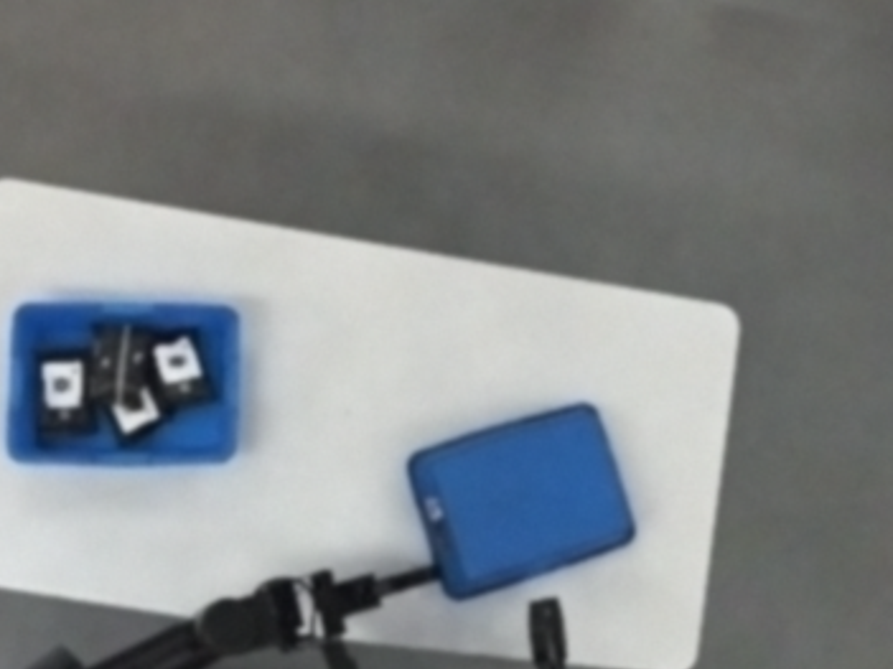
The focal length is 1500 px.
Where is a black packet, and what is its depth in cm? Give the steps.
Position in the image: (54, 413)
Opposite edges: (60, 348), (68, 437)
Size in the image = √((68 - 60)² + (437 - 348)²) = 89 px
True size ≈ 13.1 cm
Distance = focal length · true size / size in the image = 1500 · 13.1 / 89 = 220.8 cm
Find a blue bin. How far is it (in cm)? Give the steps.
Position in the image: (497, 510)
Opposite edges: (425, 531), (618, 466)
Size in the image = √((618 - 425)² + (531 - 466)²) = 204 px
True size ≈ 30.9 cm
Distance = focal length · true size / size in the image = 1500 · 30.9 / 204 = 227.2 cm
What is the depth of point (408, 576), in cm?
220.1
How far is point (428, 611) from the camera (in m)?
2.295
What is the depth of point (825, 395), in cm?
329.1
